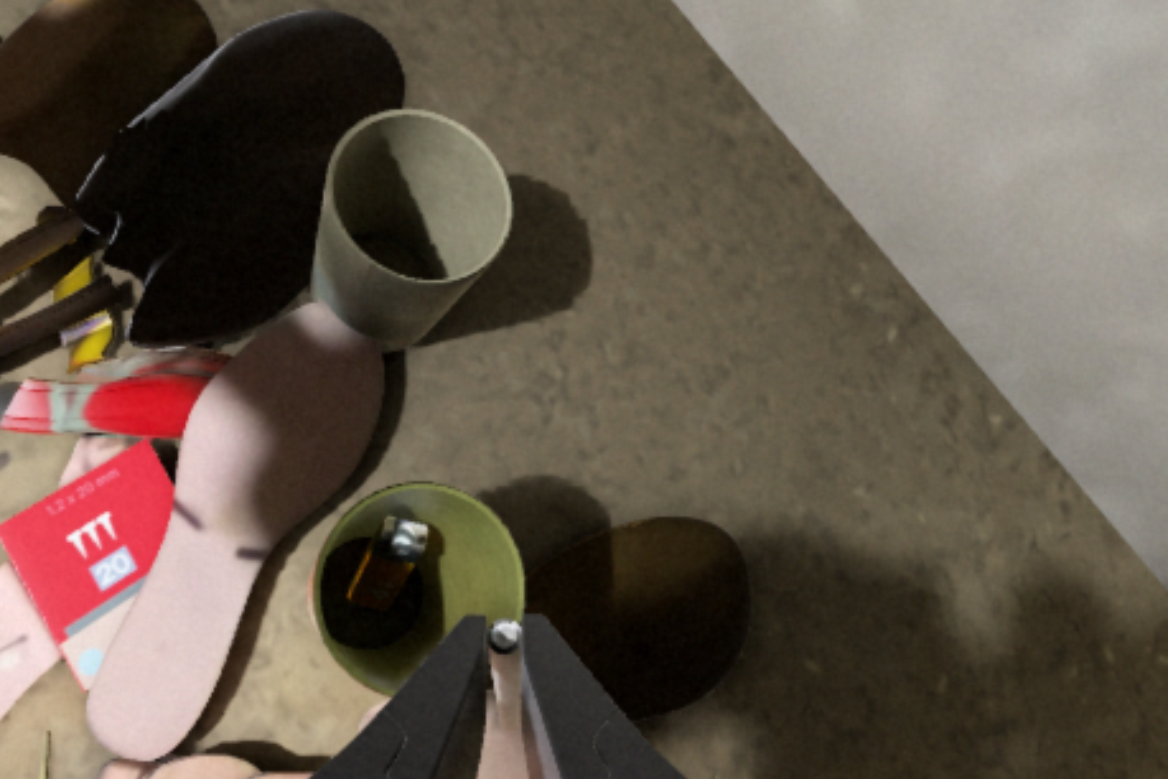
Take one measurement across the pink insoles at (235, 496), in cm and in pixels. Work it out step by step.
True size ≈ 20.2 cm
Edges: (89, 730), (345, 323)
Size in pixels = √((345 − 89)² + (730 − 323)²) = 481 px
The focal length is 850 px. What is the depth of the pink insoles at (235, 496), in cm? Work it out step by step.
Depth = focal length × true size / size in pixels = 850 × 20.2 / 481 = 35.7 cm
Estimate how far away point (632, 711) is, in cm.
42.7
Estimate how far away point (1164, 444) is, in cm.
57.8
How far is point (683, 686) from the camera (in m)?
0.44
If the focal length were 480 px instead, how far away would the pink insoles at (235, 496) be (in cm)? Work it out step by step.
Depth = focal length × true size / size in pixels = 480 × 20.2 / 481 = 20.2 cm
